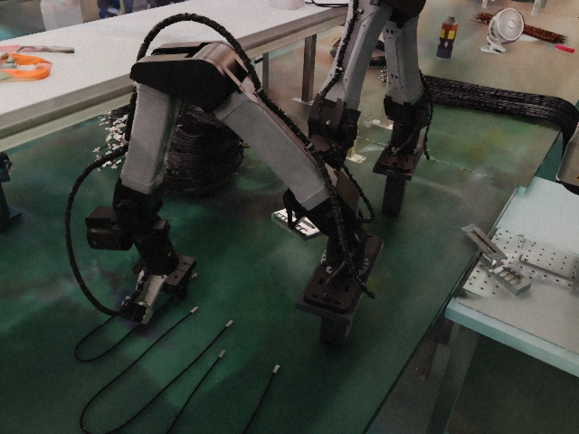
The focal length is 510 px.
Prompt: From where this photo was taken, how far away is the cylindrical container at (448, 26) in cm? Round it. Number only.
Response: 230

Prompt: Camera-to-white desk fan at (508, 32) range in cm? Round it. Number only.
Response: 242

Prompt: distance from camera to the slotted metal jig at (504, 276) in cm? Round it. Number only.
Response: 108

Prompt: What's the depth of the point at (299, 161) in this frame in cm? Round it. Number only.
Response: 70

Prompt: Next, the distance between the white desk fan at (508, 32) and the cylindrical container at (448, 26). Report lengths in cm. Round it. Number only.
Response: 35

